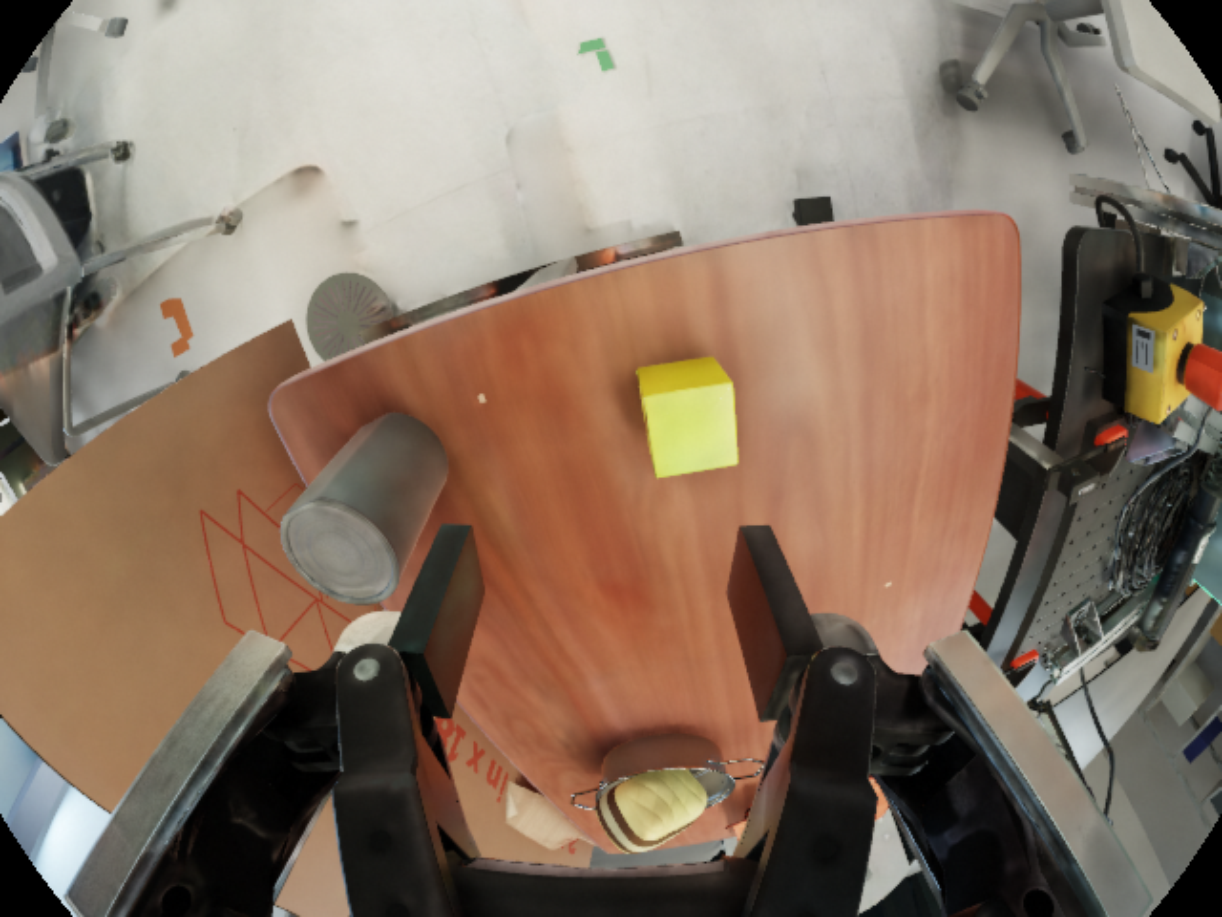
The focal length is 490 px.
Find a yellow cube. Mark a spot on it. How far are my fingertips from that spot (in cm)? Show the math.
Where the fingertips would meet: pixel (605, 547), depth ≈ 11.3 cm
Yellow cube: pixel (688, 423), depth ≈ 15.3 cm
Ahead = object depth - fingertip depth = 15.3 - 11.3 = 4.0 cm
Right of the fingertips ≈ 2.6 cm
Down from the fingertips ≈ -3.2 cm
Straight-line distance = √(ahead² + right² + down²) = √(4.0² + 2.6² + (-3.2)²) = 5.7 cm
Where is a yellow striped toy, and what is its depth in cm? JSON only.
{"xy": [669, 799], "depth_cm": 25.9}
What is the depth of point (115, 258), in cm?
44.3
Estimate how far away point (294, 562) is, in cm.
13.5
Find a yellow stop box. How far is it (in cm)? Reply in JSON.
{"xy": [1138, 383], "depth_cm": 18.6}
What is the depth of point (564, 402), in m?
0.180
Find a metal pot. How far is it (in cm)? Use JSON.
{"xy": [636, 753], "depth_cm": 28.0}
